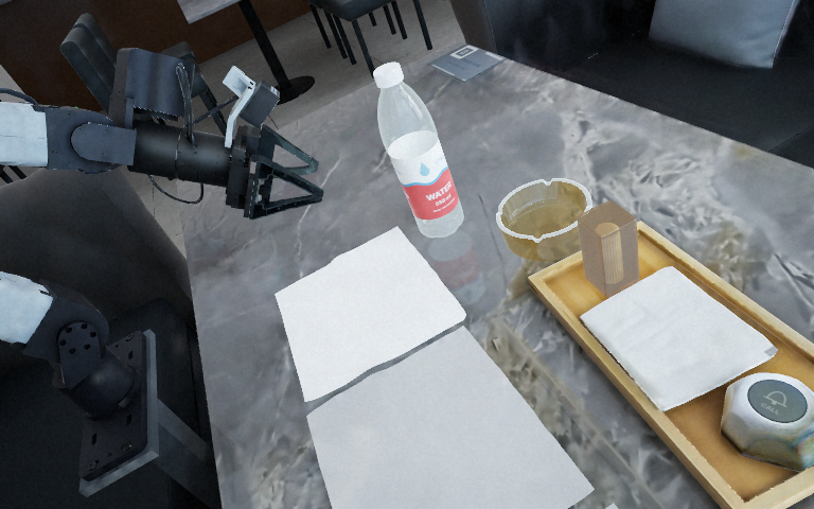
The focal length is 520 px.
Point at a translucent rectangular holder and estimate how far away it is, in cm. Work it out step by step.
Position in the image: (614, 260)
Edges: (583, 260), (637, 257)
Size in pixels = √((637 - 583)² + (260 - 257)²) = 54 px
Physical size ≈ 5.0 cm
Distance = focal length × physical size / size in pixels = 520 × 5.0 / 54 = 48.1 cm
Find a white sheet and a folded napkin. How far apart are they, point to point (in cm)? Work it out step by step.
White sheet: pixel (349, 297), depth ≈ 65.1 cm
Folded napkin: pixel (666, 331), depth ≈ 44.8 cm
Difference in the image plane ≈ 29.3 cm
Depth difference = 65.1 - 44.8 = 20.3 cm
Straight-line distance = √(difference in the image plane² + depth difference²) = √(29.3² + 20.3²) = 35.6 cm
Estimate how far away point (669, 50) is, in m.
1.44
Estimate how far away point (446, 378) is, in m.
0.52
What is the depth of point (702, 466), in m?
0.37
